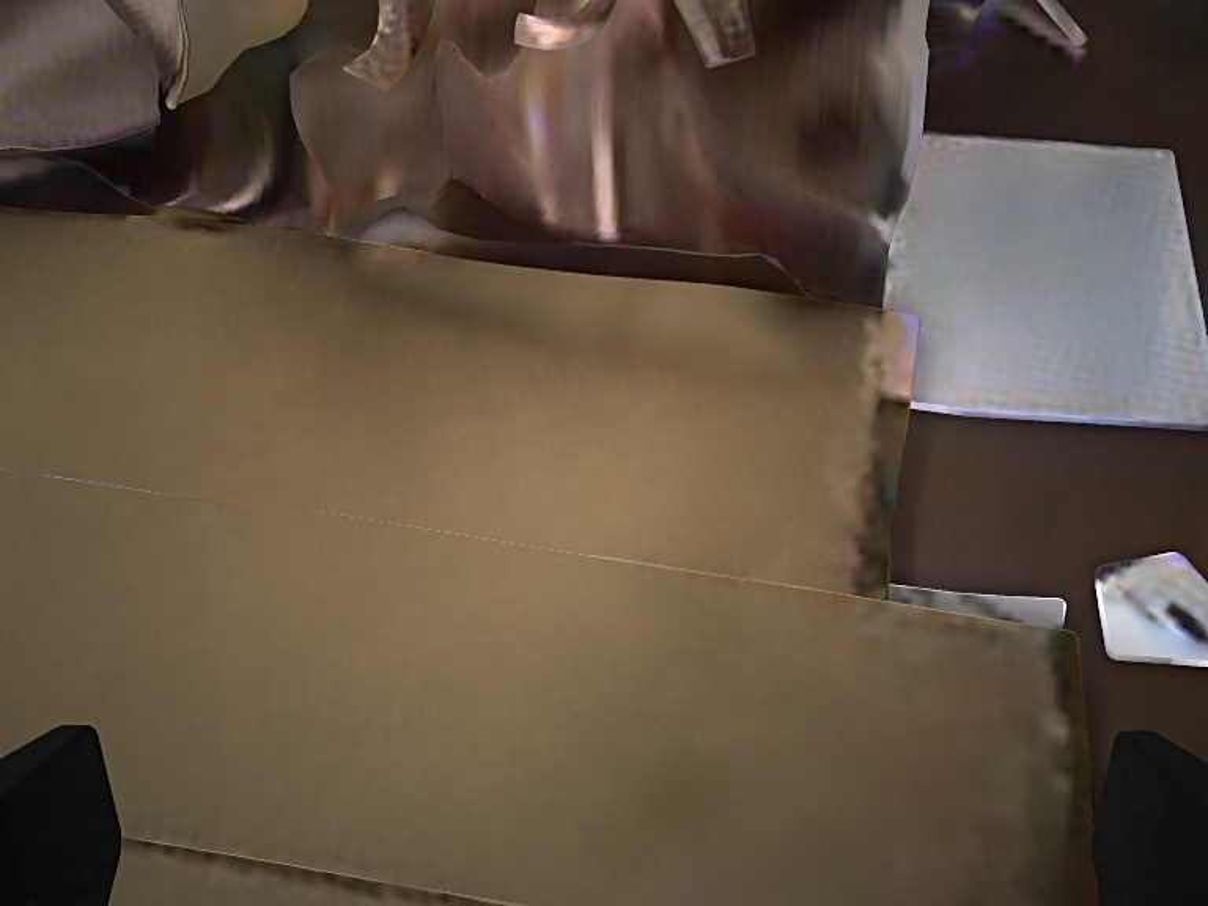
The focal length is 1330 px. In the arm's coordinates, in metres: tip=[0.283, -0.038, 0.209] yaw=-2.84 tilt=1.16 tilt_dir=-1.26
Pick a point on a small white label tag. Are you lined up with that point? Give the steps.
Small white label tag: at (1160, 620)
Spot straight below the gripper: below the image
Gap right in the image ≈ 0.139 m
Gap up in the image ≈ 0.134 m
Image right, in the arm's axes = (cos(yaw), sin(yaw)) = (cos(-2.84), sin(-2.84)) = (-0.955, -0.297)
Image up, in the arm's axes = (-sin(yaw), cos(yaw)) = (0.297, -0.955)
Move = gap right * image right + gap up * image up = 0.139 * (-0.955, -0.297) + 0.134 * (0.297, -0.955) = (-0.093, -0.169) m
New position = tip + move = (0.283, -0.038) + (-0.093, -0.169) = (0.190, -0.207) m
Distance to move = sqrt((-0.093)^2 + (-0.169)^2) = 0.193 m
Lined up (within 0.02 m)? 0.193 >= 0.02, so no
